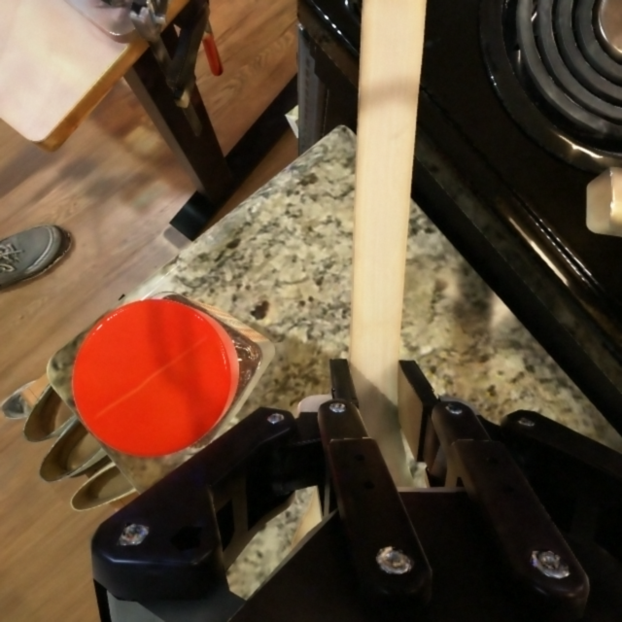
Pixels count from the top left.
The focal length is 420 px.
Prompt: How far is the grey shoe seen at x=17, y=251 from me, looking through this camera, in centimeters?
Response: The camera is 108.1 centimetres from the grey shoe seen at x=17, y=251.

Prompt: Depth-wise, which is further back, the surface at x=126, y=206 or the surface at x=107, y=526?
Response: The surface at x=126, y=206 is further away.

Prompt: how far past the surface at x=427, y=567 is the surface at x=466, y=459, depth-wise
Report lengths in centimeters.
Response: It's 2.8 centimetres farther away.

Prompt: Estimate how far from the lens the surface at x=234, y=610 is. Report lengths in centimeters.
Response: It's 7.4 centimetres away.

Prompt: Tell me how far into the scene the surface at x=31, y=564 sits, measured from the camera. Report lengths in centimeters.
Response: Roughly 109.0 centimetres from the viewpoint.

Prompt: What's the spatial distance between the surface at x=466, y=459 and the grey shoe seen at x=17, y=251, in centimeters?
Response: Somewhere around 127.0 centimetres.

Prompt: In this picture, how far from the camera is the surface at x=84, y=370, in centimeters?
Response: About 14.8 centimetres from the camera.

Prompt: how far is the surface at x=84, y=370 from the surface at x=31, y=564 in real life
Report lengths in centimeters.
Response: roughly 130.0 centimetres

